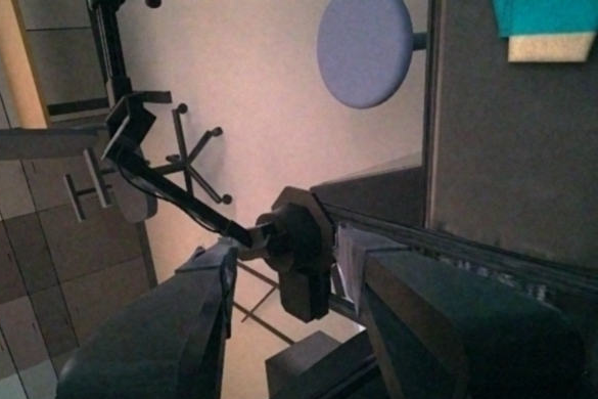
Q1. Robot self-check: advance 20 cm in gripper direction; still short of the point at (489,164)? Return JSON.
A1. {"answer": true}

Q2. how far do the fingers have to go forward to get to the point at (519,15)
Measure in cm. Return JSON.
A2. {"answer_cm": 32.3}

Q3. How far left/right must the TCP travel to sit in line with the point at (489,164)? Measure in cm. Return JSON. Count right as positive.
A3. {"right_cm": 25.0}

